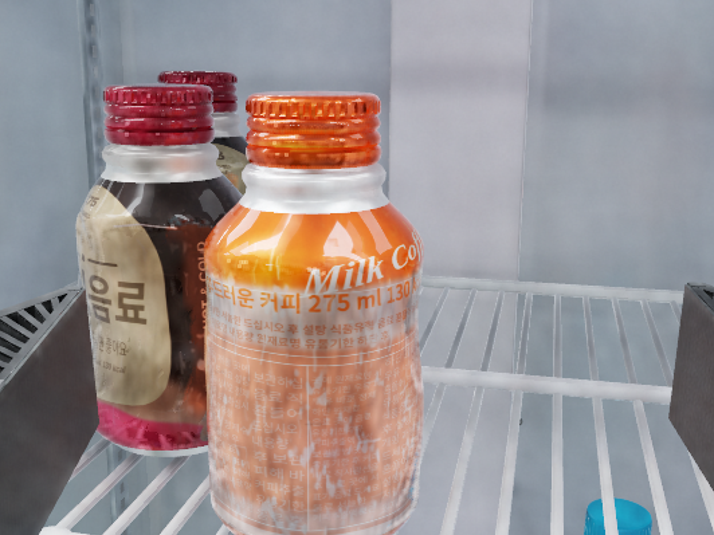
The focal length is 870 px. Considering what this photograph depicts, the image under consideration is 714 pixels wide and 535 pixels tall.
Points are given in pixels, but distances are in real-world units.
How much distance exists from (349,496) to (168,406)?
87 millimetres

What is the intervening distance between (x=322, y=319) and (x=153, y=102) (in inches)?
4.31

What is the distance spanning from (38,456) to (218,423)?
0.125 meters

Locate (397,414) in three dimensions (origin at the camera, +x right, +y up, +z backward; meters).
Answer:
(0.012, -0.042, -0.246)

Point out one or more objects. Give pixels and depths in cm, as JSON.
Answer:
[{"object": "orange capped bottle", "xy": [341, 435], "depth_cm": 23.8}]

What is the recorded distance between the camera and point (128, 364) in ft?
0.994

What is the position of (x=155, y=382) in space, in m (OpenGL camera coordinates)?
(-0.070, -0.040, -0.301)

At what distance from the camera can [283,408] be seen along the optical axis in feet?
0.770

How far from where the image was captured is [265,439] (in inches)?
9.37

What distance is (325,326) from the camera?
22.7 centimetres

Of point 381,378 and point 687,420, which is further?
point 381,378

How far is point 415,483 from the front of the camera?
26.4cm

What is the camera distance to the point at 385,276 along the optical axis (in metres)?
0.232

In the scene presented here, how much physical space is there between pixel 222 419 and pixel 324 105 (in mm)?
92

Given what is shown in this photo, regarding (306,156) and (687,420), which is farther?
(306,156)

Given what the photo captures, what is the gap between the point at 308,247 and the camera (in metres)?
0.226

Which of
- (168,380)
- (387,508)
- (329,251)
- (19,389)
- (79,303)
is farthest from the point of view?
(168,380)

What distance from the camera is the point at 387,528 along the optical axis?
25.2 centimetres
